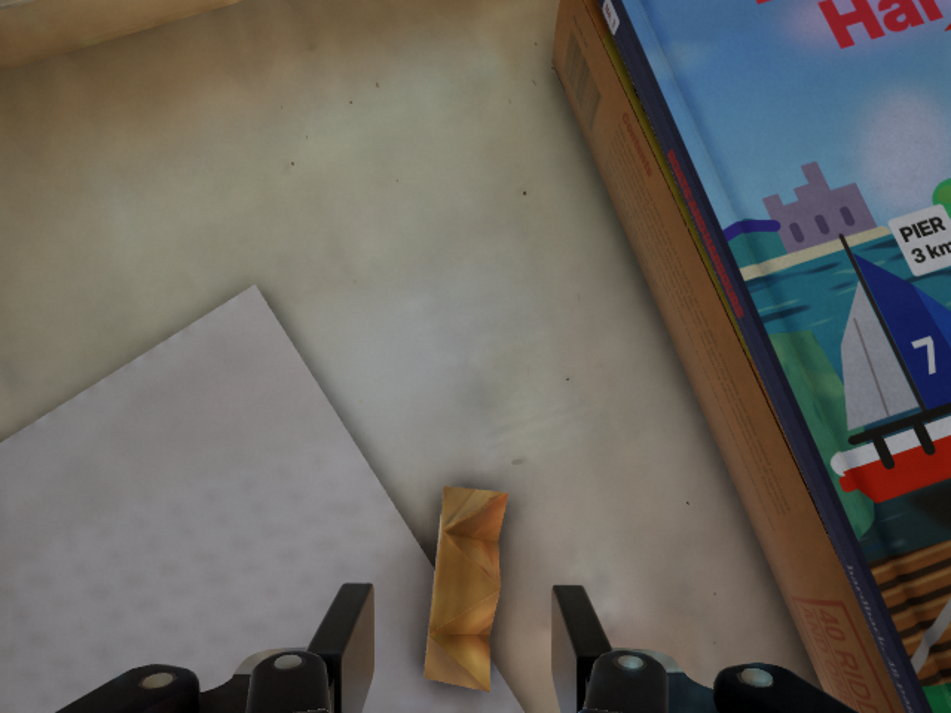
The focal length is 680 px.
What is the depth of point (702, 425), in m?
0.25
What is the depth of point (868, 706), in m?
0.20
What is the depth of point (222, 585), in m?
0.24
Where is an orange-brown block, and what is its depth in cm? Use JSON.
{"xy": [483, 516], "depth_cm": 22.8}
